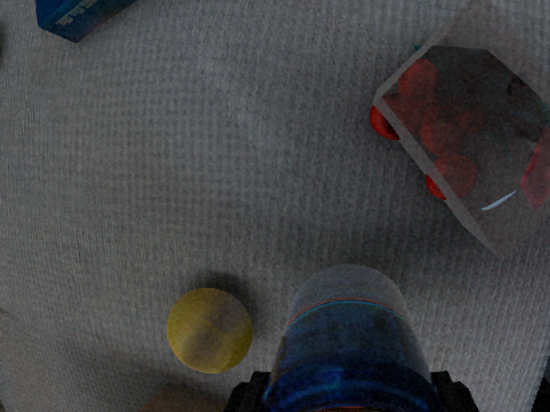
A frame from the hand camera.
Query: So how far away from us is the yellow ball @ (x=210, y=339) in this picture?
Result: 220 mm
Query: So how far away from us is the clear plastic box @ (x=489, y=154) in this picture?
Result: 145 mm
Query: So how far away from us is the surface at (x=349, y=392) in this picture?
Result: 94 mm
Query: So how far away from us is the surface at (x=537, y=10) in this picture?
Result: 189 mm
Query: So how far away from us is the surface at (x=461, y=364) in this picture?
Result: 248 mm
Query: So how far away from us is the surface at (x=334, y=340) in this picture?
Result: 115 mm
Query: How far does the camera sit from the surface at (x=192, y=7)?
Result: 243 mm
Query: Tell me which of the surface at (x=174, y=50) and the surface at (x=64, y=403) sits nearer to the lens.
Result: the surface at (x=174, y=50)
